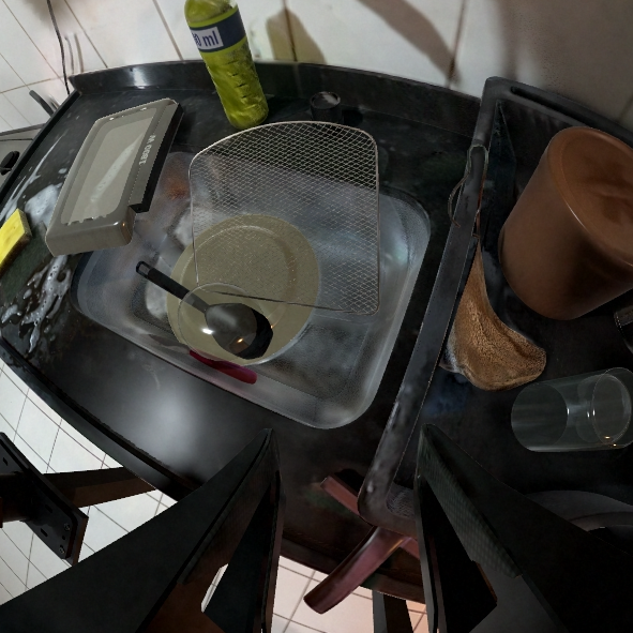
> Can you tell me which is farther away, the red handled utensil @ (236, 371) or the dark red squeegee @ (341, 587)?
[1] the red handled utensil [2] the dark red squeegee
1
> Identify whichever of the grey rectangular slab @ (117, 145) and the clear drinking glass @ (547, 411) lies farther from the camera.
[1] the clear drinking glass [2] the grey rectangular slab
2
> Between the surface at (385, 338) and the brown container @ (605, 206), what's closest to the camera?
[1] the brown container @ (605, 206) [2] the surface at (385, 338)
1
> Estimate how far from the lens the surface at (620, 495) is.
[1] 0.135 metres [2] 0.218 metres [3] 0.353 metres [4] 0.084 metres
2
